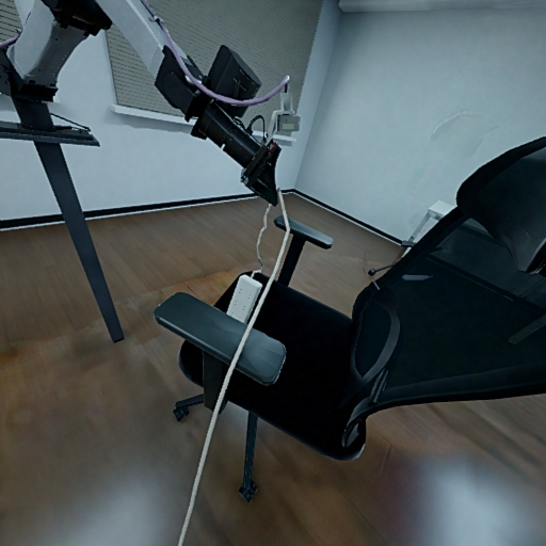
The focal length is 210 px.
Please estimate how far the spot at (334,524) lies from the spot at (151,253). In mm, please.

1910 mm

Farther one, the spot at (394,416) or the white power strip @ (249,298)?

the spot at (394,416)

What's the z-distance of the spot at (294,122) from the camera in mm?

369 mm

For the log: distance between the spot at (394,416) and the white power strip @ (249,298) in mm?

1134 mm

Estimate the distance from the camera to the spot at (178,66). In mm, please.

334 mm

